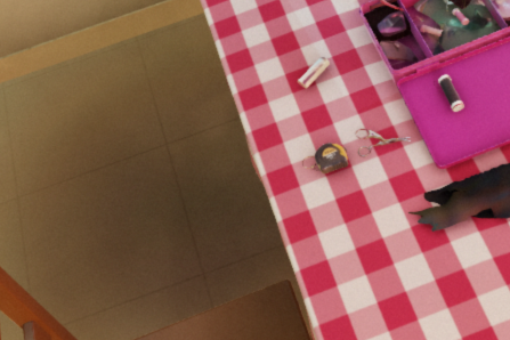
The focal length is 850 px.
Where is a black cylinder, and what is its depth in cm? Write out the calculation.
Location: (447, 89)
Edge pixels: (442, 76), (459, 110)
Apparent span = √((459 − 442)² + (110 − 76)²) = 38 px
Real span ≈ 6.2 cm
Distance = focal length × real span / apparent span = 850 × 6.2 / 38 = 138.7 cm
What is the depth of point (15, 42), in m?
2.612
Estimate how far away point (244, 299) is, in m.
1.585
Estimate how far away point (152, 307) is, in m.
2.125
